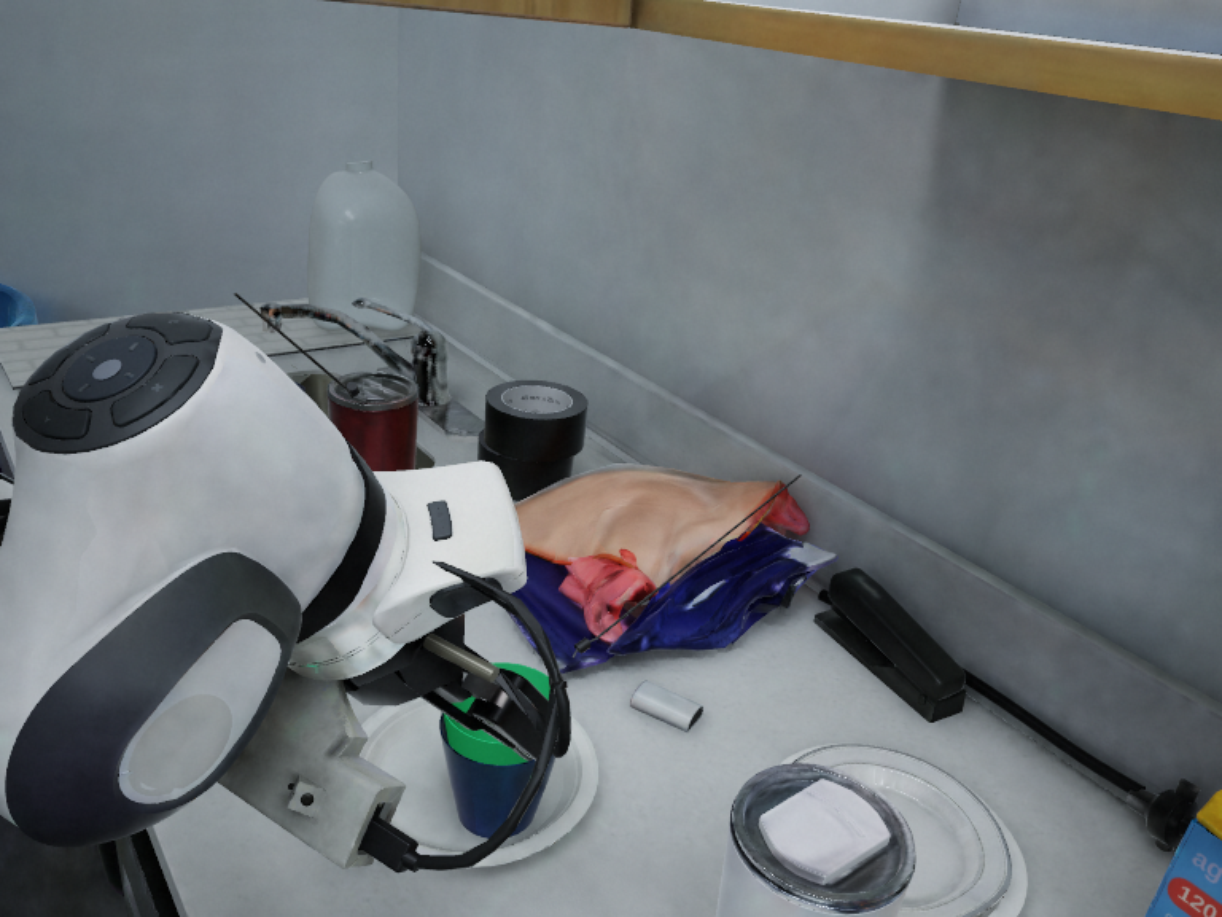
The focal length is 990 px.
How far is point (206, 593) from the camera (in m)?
0.33
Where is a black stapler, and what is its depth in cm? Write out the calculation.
Pixel: (899, 667)
Opposite edges: (829, 587), (964, 705)
Size in pixels = √((964 − 829)² + (705 − 587)²) = 179 px
True size ≈ 15.1 cm
Distance = focal length × true size ÷ size in pixels = 990 × 15.1 ÷ 179 = 83.5 cm
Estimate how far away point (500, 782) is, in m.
0.61
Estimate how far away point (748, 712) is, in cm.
79.6
